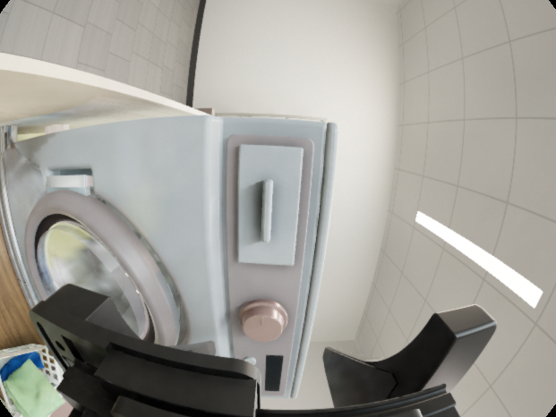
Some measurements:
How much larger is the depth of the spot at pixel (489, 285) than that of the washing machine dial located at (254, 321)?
~97.8 cm
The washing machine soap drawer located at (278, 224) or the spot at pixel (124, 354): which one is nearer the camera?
the spot at pixel (124, 354)
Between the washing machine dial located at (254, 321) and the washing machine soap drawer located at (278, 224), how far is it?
~9.7 cm
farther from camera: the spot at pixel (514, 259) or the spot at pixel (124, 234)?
the spot at pixel (514, 259)
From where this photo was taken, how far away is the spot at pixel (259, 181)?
~18.0 cm
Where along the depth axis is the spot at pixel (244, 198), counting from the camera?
~18.4 cm
